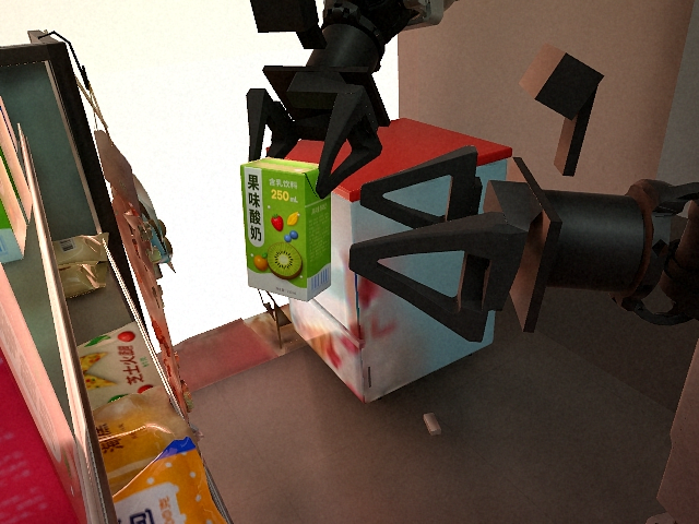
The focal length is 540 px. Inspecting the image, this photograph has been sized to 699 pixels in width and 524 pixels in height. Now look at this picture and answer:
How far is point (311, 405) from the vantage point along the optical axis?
79.79 inches

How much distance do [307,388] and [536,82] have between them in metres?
1.954

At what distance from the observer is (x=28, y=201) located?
42.8cm

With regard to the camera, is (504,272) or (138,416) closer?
(504,272)

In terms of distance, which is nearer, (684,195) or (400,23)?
(684,195)

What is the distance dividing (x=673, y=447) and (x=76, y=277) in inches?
32.89

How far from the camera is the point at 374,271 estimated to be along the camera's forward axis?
0.283 m

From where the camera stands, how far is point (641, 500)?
1.589 meters

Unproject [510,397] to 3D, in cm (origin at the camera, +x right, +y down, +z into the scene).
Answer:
(60.0, 50.6, 199.8)

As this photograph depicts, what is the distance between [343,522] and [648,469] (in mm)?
966

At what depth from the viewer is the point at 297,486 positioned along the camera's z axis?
5.602 feet

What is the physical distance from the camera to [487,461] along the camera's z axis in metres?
1.749

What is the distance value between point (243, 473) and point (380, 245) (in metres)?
1.689

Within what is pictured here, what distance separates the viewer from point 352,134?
0.439 meters

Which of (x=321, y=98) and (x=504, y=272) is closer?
(x=504, y=272)

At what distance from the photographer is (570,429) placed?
1846 mm

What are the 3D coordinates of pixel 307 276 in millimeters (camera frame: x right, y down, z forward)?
(-34, 12, 436)

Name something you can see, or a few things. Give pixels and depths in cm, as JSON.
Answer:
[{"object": "tan packet", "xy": [87, 282], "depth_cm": 63.5}, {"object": "green drink carton", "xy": [275, 221], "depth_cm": 43.0}]
